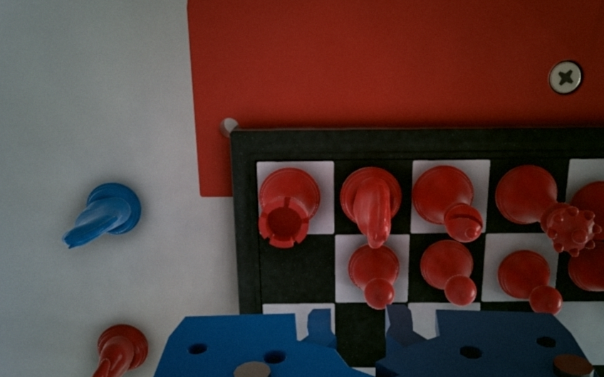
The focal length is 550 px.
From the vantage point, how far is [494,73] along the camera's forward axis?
153mm

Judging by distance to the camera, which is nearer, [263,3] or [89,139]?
[263,3]

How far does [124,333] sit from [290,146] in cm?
8.7

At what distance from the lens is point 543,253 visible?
0.520 ft

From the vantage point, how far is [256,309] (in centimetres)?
16.7

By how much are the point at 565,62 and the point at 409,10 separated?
0.046 m

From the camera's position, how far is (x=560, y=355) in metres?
0.072

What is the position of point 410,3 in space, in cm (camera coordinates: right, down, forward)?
(2.9, -5.0, 14.9)

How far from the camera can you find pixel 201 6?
15.2 centimetres

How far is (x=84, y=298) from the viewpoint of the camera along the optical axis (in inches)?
7.35

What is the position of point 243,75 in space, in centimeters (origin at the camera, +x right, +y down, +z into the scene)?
(-1.6, -3.2, 15.6)

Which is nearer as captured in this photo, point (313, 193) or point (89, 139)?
point (313, 193)

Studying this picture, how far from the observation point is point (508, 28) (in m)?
0.150

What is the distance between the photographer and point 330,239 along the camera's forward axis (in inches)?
6.30

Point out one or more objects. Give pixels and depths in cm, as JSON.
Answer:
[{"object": "red knight", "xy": [129, 351], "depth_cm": 18.1}, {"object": "blue knight", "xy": [115, 205], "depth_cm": 16.6}, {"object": "red pawn", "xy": [596, 261], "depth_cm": 15.1}, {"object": "red queen", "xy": [533, 186], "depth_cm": 14.4}, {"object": "red rook", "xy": [281, 188], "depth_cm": 14.7}]

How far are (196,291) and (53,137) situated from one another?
6.6cm

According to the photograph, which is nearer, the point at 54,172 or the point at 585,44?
the point at 585,44

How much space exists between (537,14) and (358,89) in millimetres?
52
